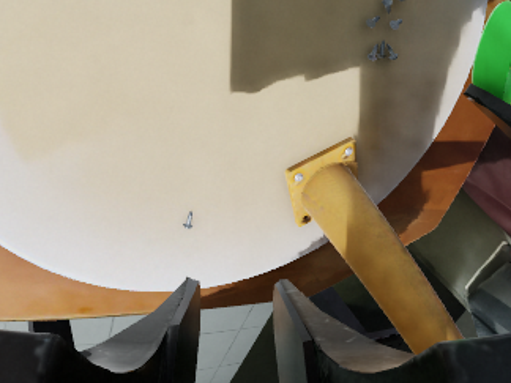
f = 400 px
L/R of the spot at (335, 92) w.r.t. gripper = Right
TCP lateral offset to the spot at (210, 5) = Left: 1.3 centimeters
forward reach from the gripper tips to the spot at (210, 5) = 13.2 centimeters
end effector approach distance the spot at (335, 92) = 16.2 centimeters
